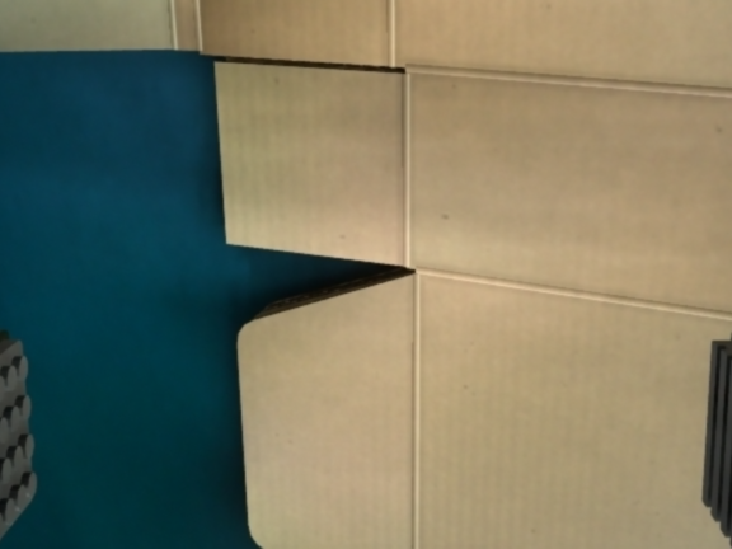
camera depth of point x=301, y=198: 28 cm
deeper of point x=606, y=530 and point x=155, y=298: point x=155, y=298
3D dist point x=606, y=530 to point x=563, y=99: 11 cm
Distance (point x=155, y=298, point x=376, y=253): 9 cm
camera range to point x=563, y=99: 25 cm
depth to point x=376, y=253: 28 cm
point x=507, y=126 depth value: 26 cm
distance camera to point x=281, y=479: 32 cm
